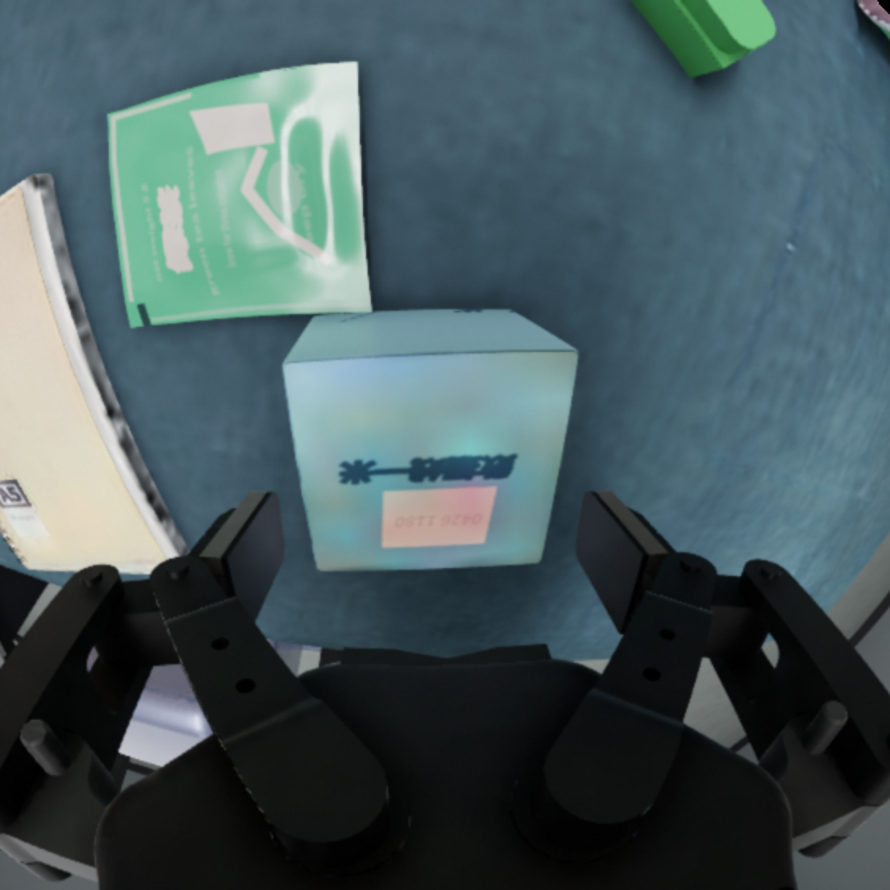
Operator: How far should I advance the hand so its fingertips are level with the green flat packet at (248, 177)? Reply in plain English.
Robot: Ignoring sideways offset, the green flat packet at (248, 177) is ahead of the fingertips along the gripper's pointing direction by 3.3 cm.
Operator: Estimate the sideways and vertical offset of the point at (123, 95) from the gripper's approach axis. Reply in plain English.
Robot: The sideways and vertical offset from the gripper's axis to the point at (123, 95) is 11.6 cm left and 15.3 cm up.
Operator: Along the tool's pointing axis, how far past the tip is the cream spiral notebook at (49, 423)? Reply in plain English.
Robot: Projected onto the approach axis, the distance from the fingertips to the cream spiral notebook at (49, 423) comes to 4.8 cm.
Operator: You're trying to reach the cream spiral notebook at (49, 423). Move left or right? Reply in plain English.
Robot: Measured against the claw, the cream spiral notebook at (49, 423) lies left.
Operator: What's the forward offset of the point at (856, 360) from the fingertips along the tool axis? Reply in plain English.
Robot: Along the gripper's pointing direction, the point at (856, 360) lies ahead of the fingertips by 5.7 cm.
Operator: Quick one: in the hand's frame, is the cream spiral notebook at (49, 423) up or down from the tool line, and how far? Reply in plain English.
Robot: In the end effector frame, the vertical misalignment between the approach axis and the cream spiral notebook at (49, 423) is 1.7 cm up.
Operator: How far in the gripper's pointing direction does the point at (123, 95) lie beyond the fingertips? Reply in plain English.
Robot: The fingertips would come level with the point at (123, 95) after a forward move of 3.0 cm.
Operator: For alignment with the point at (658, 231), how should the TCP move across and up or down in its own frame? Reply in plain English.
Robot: Aligning the claw with the point at (658, 231) in gripper coordinates takes 9.0 cm right and 9.4 cm up.
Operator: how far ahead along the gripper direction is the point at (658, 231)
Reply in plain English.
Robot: Depth-wise, along the approach, the point at (658, 231) lies in front of the fingers by 4.6 cm.
